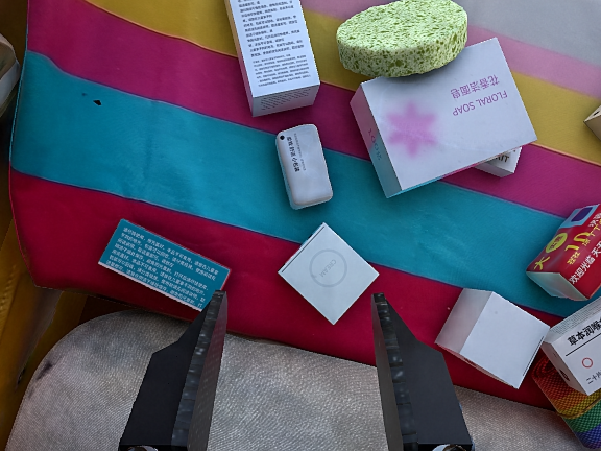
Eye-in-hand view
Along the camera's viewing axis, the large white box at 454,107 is 0.281 metres out.
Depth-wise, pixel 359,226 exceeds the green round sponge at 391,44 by 0.050 metres.
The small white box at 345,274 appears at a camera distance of 0.282 metres.
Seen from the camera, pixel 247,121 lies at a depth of 0.321 metres.
